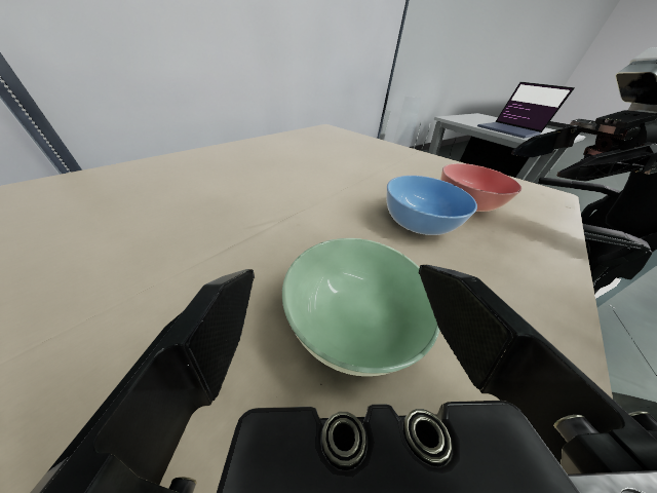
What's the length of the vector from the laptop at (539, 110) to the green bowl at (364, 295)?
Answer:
They're about 179.1 centimetres apart.
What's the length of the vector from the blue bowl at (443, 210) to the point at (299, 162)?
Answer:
They're about 35.4 centimetres apart.
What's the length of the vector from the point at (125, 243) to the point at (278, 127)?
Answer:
They're about 77.5 centimetres apart.
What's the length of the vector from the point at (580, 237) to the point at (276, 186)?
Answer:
They're about 56.0 centimetres apart.
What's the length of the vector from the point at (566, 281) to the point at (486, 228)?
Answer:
They're about 12.4 centimetres apart.
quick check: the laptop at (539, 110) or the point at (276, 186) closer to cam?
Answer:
That would be the point at (276, 186).
